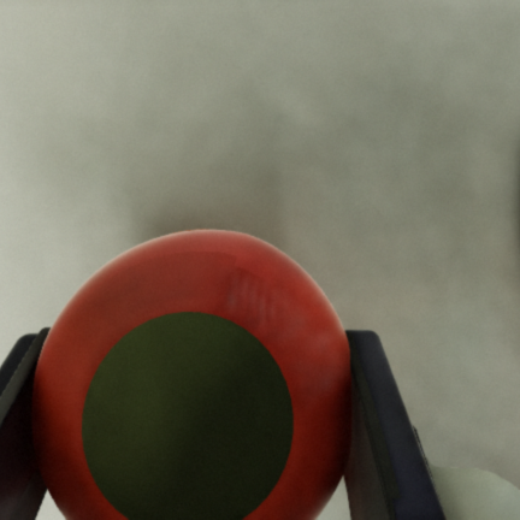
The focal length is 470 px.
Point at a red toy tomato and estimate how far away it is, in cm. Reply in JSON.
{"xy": [205, 401], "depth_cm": 6.7}
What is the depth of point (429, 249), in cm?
15.5
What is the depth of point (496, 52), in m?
0.15
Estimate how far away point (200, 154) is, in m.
0.15
